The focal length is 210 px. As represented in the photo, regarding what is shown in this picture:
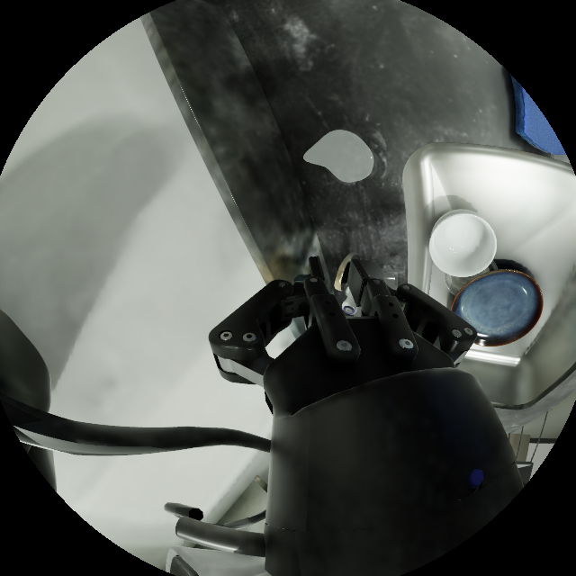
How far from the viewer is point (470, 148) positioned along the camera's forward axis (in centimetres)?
17.2

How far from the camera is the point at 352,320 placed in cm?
9.6

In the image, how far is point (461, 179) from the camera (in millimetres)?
215

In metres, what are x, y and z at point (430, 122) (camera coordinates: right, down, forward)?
(0.121, -0.140, 0.112)

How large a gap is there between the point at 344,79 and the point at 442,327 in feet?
0.695

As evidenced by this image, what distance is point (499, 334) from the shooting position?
0.310m

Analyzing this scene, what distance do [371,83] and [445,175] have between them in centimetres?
20.3

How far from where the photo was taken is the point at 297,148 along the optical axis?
201 mm

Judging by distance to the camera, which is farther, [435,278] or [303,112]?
[435,278]

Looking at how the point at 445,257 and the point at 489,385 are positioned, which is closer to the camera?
the point at 445,257

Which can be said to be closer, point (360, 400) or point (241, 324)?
point (360, 400)

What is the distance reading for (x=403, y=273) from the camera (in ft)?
0.788

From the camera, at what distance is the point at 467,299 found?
330 millimetres

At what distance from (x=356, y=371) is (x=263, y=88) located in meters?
0.268

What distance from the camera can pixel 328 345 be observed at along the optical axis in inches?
2.97

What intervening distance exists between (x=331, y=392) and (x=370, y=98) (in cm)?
21.8

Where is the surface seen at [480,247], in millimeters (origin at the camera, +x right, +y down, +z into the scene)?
(325, -68, 252)

